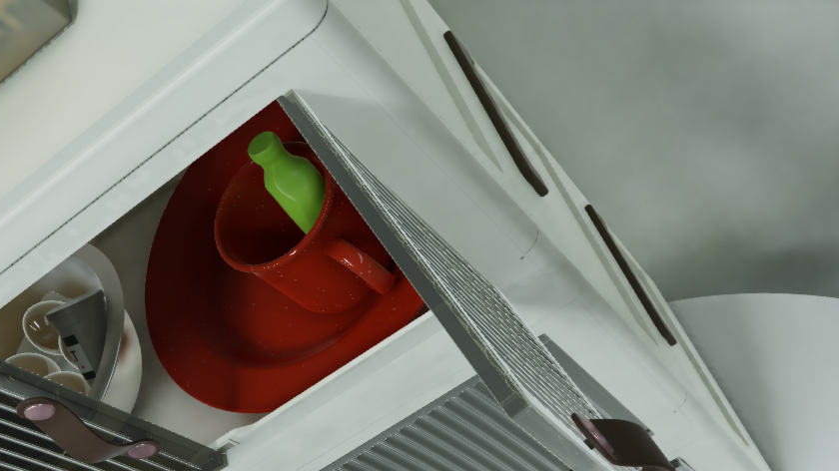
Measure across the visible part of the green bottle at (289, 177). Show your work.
True size ≈ 3.0 cm
Opposite edges: (270, 194), (309, 160)
Size in pixels = sqrt((309 - 270)^2 + (194 - 160)^2) = 52 px
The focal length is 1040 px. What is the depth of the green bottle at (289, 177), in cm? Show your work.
Distance from the camera = focal length * true size / size in pixels = 1040 * 3.0 / 52 = 60.0 cm
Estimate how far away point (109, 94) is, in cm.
42.4
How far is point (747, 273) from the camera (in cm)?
126.0
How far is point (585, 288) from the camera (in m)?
0.597
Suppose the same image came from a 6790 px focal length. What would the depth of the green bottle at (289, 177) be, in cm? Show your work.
Distance from the camera = focal length * true size / size in pixels = 6790 * 3.0 / 52 = 391.7 cm
